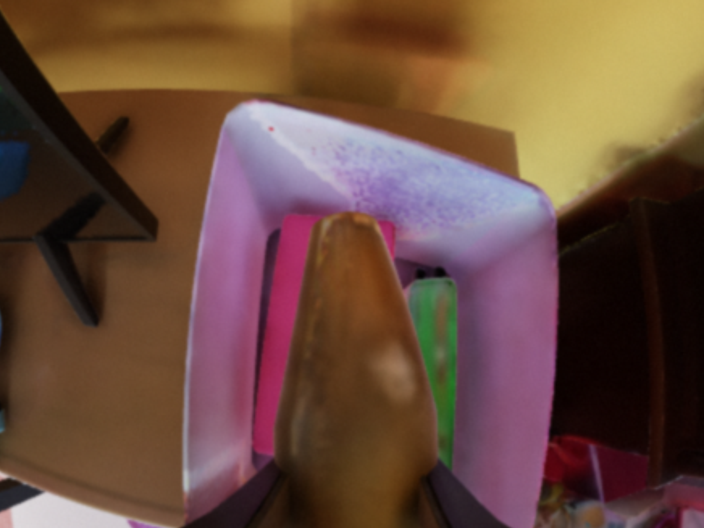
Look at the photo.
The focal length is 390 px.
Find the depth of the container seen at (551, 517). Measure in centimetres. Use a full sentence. The container seen at (551, 517) sits 63.2 centimetres from the camera.
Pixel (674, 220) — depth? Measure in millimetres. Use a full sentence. In camera coordinates, pixel (674, 220) has a depth of 378 millimetres.
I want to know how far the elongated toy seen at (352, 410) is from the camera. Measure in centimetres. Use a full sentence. The elongated toy seen at (352, 410) appears at a camera distance of 7.0 centimetres.
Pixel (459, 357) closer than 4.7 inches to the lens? no
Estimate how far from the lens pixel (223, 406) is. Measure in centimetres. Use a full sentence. Measured from the camera, pixel (223, 406) is 15.2 centimetres away.
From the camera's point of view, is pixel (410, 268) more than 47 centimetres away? no
